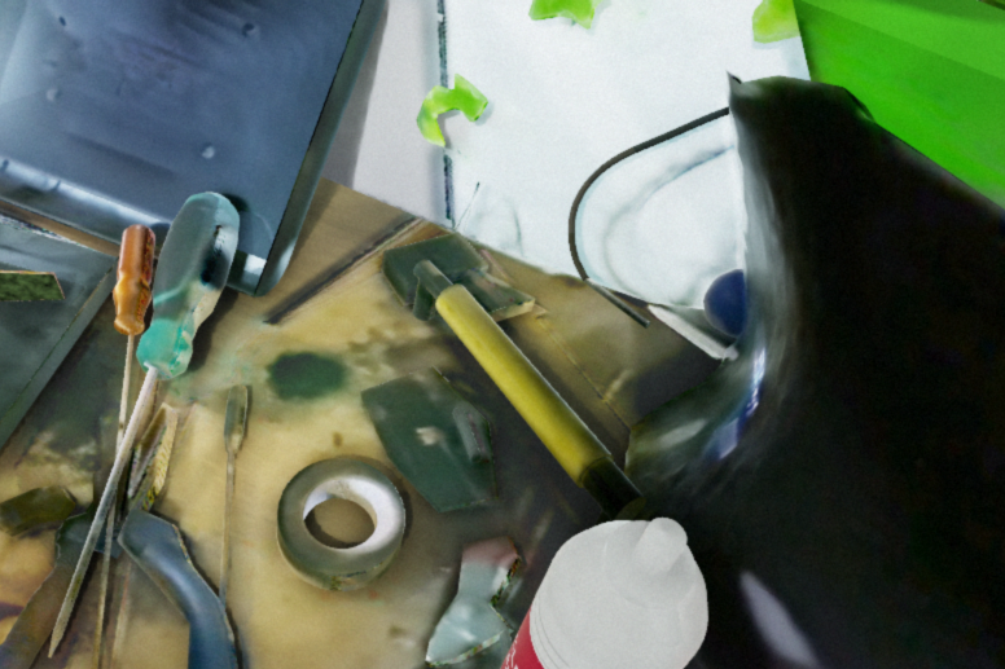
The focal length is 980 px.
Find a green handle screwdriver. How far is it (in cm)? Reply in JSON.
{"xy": [176, 315], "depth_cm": 52.6}
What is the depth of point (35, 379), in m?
0.51
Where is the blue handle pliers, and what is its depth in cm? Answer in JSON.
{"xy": [146, 545], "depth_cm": 46.9}
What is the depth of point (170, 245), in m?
0.54
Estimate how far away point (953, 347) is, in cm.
41.9
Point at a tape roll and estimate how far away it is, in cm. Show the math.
Pixel: (334, 474)
Opposite edges: (340, 458), (340, 591)
Size in the image = 591 − 458 = 133 px
Physical size ≈ 7.0 cm
Depth = focal length × physical size ÷ size in the image = 980 × 7.0 ÷ 133 = 51.6 cm
